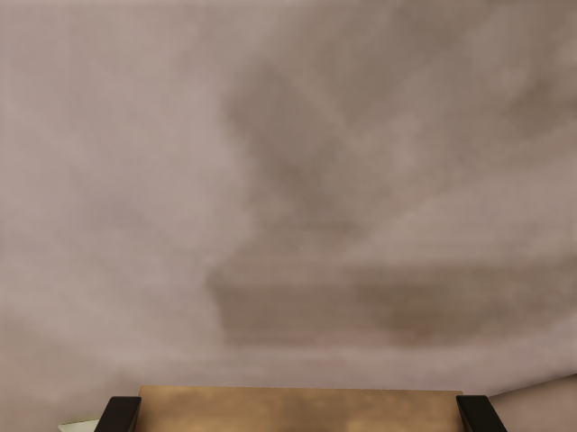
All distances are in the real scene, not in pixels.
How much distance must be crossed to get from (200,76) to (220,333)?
0.247ft

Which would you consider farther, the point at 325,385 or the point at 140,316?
the point at 325,385

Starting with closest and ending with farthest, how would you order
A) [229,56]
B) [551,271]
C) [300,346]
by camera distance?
[229,56], [551,271], [300,346]

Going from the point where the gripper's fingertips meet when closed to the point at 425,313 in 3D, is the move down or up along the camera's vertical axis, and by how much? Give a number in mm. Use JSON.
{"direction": "up", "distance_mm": 22}

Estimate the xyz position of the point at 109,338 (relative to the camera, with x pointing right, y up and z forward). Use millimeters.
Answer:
(-50, -34, 144)

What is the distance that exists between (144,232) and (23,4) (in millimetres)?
52

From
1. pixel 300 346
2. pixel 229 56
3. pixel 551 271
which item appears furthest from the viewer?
pixel 300 346

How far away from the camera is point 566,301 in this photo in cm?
13.3

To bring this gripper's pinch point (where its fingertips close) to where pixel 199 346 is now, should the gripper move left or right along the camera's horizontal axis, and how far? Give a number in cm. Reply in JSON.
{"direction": "left", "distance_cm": 2.8}

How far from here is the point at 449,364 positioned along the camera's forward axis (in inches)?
5.94

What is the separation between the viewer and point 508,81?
94 mm

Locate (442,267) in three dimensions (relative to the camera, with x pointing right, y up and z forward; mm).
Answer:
(37, -13, 125)

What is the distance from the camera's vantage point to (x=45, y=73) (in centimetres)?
9.3

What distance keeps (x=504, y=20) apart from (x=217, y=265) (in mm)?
80

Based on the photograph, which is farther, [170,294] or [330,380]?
[330,380]

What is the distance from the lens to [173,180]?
10.9cm

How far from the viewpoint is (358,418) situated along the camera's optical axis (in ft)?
0.377

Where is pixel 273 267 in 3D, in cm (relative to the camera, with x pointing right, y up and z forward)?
(-0.4, -1.3, 12.5)

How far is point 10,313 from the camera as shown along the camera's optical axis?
0.137 m

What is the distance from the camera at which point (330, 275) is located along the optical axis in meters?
0.127

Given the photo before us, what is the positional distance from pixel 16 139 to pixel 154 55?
0.114ft

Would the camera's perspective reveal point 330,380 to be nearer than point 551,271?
No

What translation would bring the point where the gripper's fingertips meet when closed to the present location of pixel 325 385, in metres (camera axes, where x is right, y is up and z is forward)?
(0.009, -0.004, 0.027)

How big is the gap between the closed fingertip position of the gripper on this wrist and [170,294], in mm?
43

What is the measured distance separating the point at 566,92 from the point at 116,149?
0.283 feet

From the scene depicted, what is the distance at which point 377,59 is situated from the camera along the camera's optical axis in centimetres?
9.1

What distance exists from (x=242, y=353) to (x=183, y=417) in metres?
0.035
